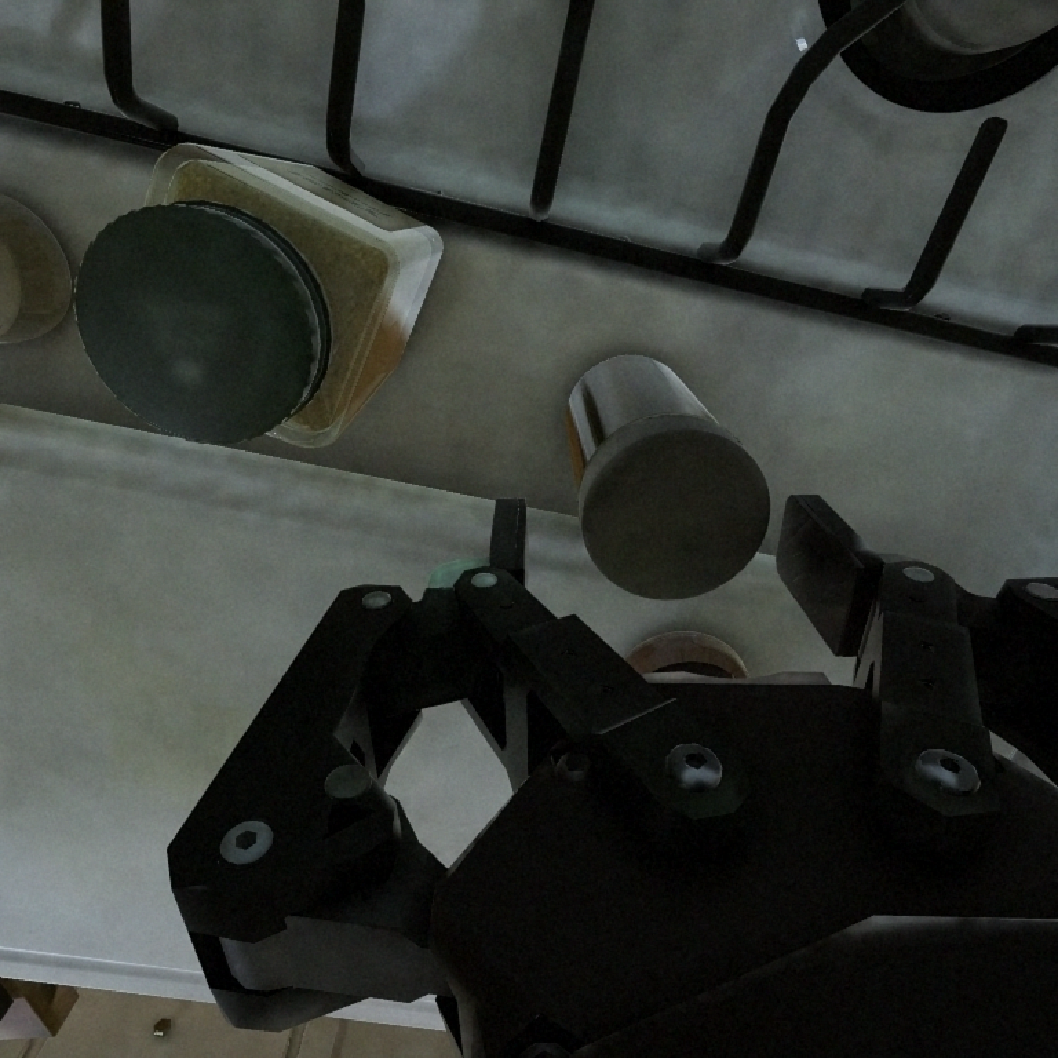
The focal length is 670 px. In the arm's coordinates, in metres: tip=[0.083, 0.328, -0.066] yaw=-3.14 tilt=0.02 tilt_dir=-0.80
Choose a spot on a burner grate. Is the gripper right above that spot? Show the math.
Burner grate: at (1033, 342)
Spot straight below the gripper: (644, 511)
Error right in the picture ≈ 0.138 m
Error up in the picture ≈ 0.032 m
Picture right, in the arm's axes = (cos(yaw), sin(yaw)) = (cos(-3.14), sin(-3.14)) = (-1.000, -0.002)
Picture up, in the arm's axes = (-sin(yaw), cos(yaw)) = (0.002, -1.000)
Move = error right × picture right + error up × picture up = 0.138 × (-1.000, -0.002) + 0.032 × (0.002, -1.000) = (-0.138, -0.032) m
Target = tip + move = (0.083, 0.328) + (-0.138, -0.032) = (-0.055, 0.296) m
Distance to move = √((-0.138)² + (-0.032)²) = 0.142 m
Lined up (within 0.02 m)? 0.142 ≥ 0.02, so no
